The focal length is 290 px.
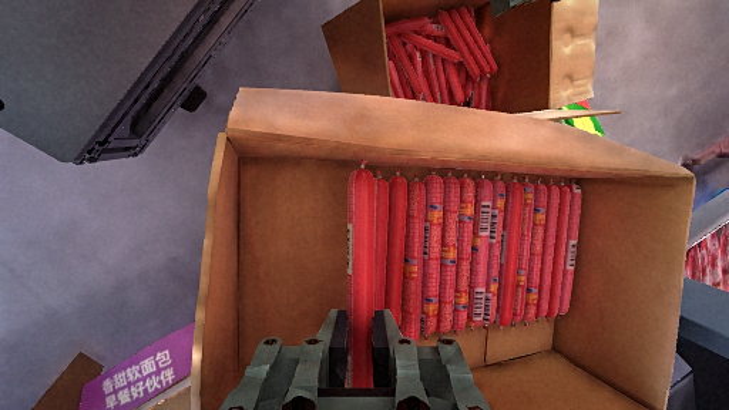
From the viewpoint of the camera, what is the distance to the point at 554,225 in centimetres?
29.0

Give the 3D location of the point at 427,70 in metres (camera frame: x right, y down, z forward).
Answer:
(0.127, -0.269, 0.571)

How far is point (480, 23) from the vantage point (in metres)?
0.59

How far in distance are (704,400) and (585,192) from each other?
12.32 inches

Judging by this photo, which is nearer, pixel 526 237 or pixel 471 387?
pixel 471 387

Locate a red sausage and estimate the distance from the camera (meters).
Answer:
[409,259], 0.237 meters

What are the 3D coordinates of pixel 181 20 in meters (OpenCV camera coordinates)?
(-0.158, -0.159, 0.247)

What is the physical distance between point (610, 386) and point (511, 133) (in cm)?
27.7

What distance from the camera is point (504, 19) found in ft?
1.75

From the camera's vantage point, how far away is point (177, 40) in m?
0.26

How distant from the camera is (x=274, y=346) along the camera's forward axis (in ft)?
0.42

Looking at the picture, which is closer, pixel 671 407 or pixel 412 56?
pixel 671 407

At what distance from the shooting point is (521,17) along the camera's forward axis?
501mm

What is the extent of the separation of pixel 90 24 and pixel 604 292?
0.52 meters

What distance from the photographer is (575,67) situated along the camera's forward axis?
49.3cm

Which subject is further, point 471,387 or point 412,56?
point 412,56

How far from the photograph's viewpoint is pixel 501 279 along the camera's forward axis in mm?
276

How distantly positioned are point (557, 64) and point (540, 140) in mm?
387
